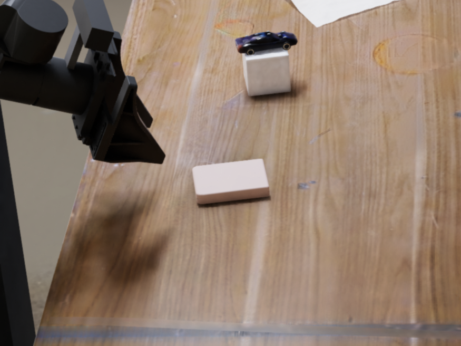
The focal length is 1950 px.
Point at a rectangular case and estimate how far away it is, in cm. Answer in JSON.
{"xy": [221, 185], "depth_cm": 222.9}
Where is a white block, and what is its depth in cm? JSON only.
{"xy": [257, 74], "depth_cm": 240.5}
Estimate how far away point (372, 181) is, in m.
2.249
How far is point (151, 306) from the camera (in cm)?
206.5
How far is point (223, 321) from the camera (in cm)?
203.7
